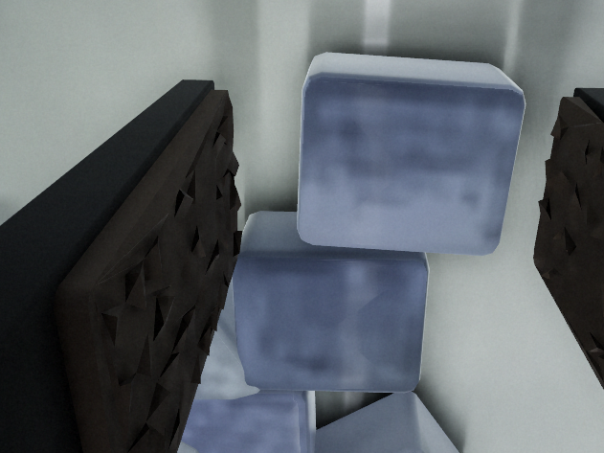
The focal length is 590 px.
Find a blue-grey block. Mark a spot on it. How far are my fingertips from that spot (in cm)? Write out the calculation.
Where the fingertips would meet: at (390, 180), depth: about 8.0 cm
Blue-grey block: at (374, 166), depth: about 8.6 cm
Ahead = object depth - fingertip depth = 8.6 - 8.0 = 0.6 cm
Right of the fingertips: about -0.2 cm
Down from the fingertips: about -0.2 cm
Distance = sqrt(ahead^2 + right^2 + down^2) = sqrt(0.6^2 + (-0.2)^2 + (-0.2)^2) = 0.7 cm
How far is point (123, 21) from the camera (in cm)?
9.5
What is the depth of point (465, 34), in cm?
9.6
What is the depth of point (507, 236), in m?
0.110
